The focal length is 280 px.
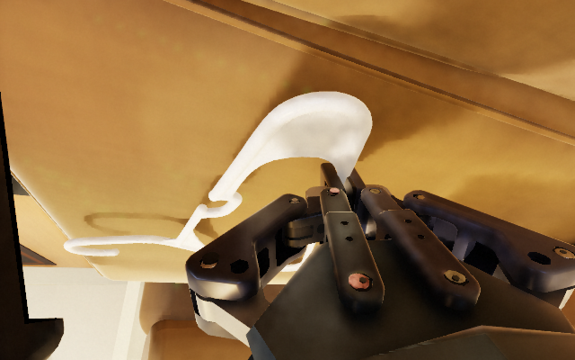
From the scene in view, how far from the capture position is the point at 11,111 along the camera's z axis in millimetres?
143

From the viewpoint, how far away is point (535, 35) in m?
0.129

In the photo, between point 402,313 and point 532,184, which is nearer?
point 402,313

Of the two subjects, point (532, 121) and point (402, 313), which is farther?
point (532, 121)

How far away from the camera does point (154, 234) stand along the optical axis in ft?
1.004

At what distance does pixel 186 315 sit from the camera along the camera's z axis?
667 mm

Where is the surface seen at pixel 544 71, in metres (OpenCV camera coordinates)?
(0.145, -0.061, 0.159)

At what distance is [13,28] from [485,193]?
303mm

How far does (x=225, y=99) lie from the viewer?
140 mm

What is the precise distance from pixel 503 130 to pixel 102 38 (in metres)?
0.220

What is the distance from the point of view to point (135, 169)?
0.192 meters

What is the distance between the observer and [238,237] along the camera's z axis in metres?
0.098

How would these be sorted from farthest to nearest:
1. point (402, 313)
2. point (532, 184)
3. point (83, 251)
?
point (83, 251)
point (532, 184)
point (402, 313)

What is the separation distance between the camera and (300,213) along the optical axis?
117mm

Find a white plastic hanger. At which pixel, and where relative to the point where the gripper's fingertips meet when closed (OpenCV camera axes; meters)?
(317, 123), offset (-0.018, -0.019, -0.066)

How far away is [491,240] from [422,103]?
3.30 inches

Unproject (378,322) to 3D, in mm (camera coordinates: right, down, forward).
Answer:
(23, 35, 70)

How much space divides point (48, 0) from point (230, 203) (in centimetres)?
12.2
